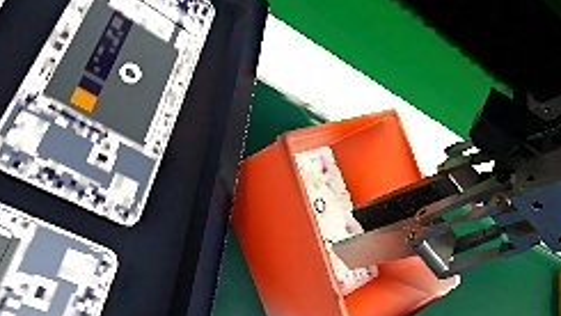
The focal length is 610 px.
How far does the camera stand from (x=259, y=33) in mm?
407

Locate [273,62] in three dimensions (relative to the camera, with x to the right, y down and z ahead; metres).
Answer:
(-0.005, -0.074, 0.465)

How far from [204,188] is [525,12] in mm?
672

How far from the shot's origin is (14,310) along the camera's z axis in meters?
0.278

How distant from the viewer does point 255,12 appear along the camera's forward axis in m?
0.411

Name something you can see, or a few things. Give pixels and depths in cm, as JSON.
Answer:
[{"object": "red bin", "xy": [273, 184], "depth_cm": 36.4}]

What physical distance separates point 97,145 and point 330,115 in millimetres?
215

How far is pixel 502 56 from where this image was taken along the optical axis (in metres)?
0.840

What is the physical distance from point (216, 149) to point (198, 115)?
30 mm

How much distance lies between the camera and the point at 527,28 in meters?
0.869

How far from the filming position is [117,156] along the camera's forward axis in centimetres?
33.0

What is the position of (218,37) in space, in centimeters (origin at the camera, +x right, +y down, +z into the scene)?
(-4.1, -8.1, 41.0)

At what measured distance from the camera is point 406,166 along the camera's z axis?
17.04 inches

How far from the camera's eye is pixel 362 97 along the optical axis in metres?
0.523
